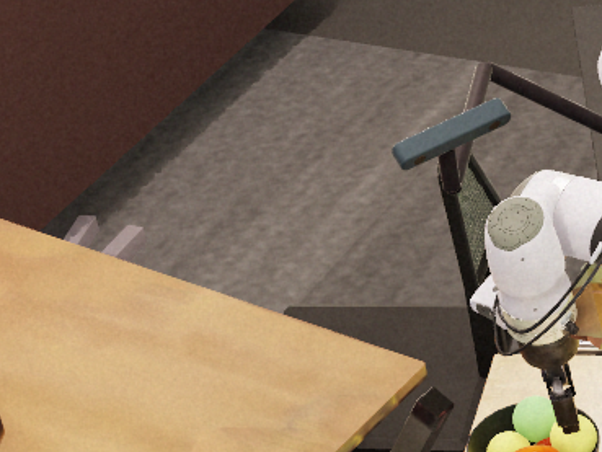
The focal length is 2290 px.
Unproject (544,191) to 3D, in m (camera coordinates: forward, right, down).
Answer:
(2.699, 0.287, -0.040)

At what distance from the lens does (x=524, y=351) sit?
2.784 metres

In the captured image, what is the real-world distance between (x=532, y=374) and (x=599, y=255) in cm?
49.2

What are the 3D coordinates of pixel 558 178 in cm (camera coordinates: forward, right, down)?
(272.8, 30.7, -5.6)

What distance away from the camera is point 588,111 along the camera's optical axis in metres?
3.595

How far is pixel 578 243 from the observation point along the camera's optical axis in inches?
106.13

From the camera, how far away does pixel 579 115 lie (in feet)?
11.761

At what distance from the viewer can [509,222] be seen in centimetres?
265.5

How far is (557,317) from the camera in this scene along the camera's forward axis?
8.610ft

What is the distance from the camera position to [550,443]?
2.942m

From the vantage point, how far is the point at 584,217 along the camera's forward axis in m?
2.683

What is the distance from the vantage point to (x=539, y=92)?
3532 millimetres

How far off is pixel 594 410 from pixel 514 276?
0.457 m

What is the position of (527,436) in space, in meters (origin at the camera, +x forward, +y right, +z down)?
(2.949, 0.292, 0.271)
